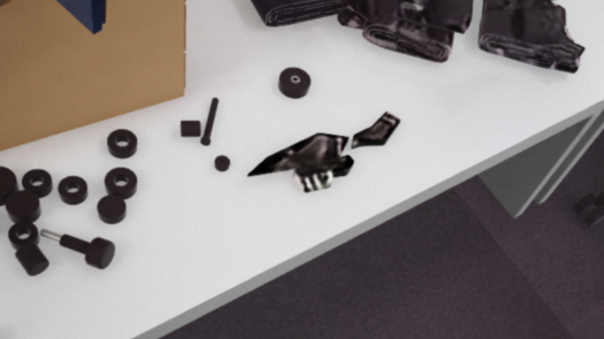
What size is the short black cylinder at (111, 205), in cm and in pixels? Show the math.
True size: about 2.2 cm
Edges: (111, 194), (111, 224)
Apparent size = 224 - 194 = 30 px
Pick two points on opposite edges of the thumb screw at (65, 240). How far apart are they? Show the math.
True size: about 5.3 cm
Edges: (40, 231), (113, 258)
Apparent size = sqrt((113 - 40)^2 + (258 - 231)^2) = 78 px
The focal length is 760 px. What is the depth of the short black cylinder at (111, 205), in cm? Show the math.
Distance = focal length * true size / apparent size = 760 * 2.2 / 30 = 55.7 cm
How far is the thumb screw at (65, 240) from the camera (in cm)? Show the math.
Distance = focal length * true size / apparent size = 760 * 5.3 / 78 = 51.6 cm
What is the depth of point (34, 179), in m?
0.546
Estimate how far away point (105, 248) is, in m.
0.514
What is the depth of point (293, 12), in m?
0.681
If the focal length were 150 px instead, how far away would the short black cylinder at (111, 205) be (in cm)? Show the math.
Distance = focal length * true size / apparent size = 150 * 2.2 / 30 = 11.0 cm
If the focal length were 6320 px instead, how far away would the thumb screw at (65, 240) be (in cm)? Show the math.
Distance = focal length * true size / apparent size = 6320 * 5.3 / 78 = 429.4 cm
